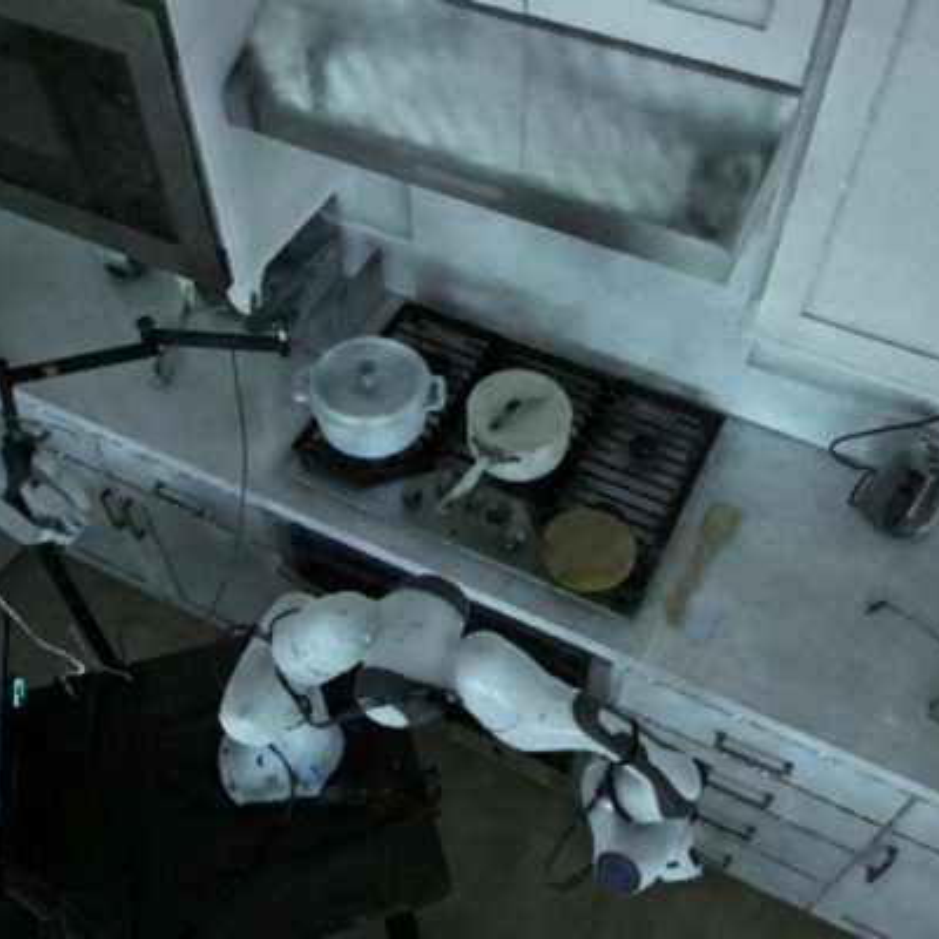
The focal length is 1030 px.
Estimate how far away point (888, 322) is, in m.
1.484
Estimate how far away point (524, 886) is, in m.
2.511
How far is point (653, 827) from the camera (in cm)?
150.3
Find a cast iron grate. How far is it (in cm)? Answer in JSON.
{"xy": [527, 353], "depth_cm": 223.1}
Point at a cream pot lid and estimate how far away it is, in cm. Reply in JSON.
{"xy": [501, 409], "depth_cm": 197.1}
